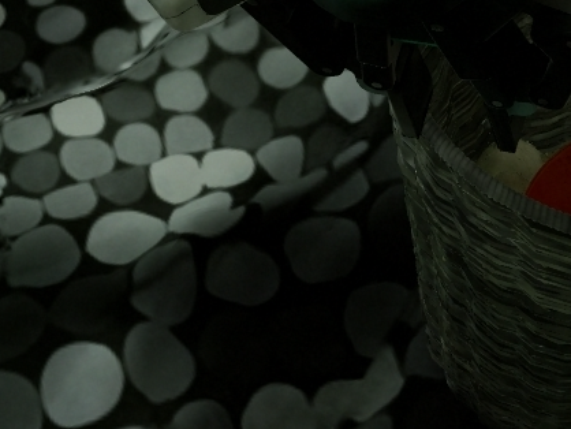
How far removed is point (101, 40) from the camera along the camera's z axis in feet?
4.551

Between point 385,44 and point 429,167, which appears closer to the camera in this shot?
point 385,44

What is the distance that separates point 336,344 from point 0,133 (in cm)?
22.3

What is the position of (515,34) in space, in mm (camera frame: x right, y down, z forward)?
(84, -65, 884)

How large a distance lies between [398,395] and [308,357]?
0.050m

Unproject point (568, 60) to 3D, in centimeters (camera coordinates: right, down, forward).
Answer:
(9.8, -5.3, 84.4)

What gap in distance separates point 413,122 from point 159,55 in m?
0.442

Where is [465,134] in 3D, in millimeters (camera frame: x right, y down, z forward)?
(91, -41, 1241)

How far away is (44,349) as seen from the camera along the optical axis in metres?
1.209

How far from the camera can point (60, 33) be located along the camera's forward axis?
139.0 cm

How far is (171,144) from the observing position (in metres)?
1.310

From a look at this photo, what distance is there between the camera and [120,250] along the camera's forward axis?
4.118 ft

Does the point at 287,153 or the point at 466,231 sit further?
the point at 287,153

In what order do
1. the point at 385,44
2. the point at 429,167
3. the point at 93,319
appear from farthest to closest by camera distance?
the point at 93,319 → the point at 429,167 → the point at 385,44

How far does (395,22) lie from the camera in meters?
0.810

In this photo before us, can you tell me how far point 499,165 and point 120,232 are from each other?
20.1 cm

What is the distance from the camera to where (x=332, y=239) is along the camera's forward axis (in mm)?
1287

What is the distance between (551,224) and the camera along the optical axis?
96.4 cm

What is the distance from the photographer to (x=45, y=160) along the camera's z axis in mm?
1307

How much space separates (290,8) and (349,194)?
43.8cm

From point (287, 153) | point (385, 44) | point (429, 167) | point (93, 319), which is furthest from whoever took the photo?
point (287, 153)

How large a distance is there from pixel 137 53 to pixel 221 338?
21.8cm
